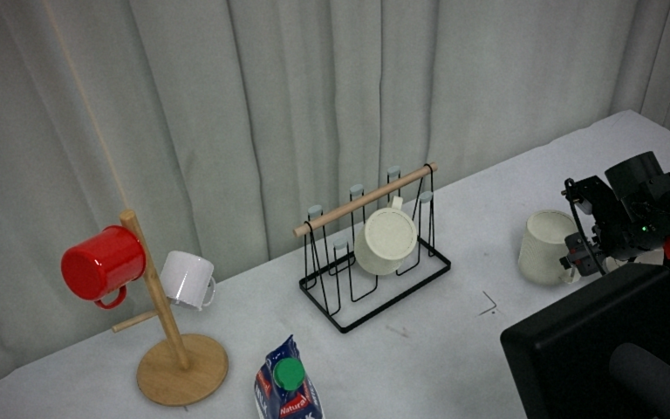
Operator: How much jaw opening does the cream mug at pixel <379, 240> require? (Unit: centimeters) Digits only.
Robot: 8.1
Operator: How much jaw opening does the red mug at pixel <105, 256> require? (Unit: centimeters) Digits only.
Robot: 9.2
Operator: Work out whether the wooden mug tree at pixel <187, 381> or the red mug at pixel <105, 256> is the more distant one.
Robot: wooden mug tree
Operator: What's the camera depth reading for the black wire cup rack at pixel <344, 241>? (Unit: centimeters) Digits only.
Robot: 93.1
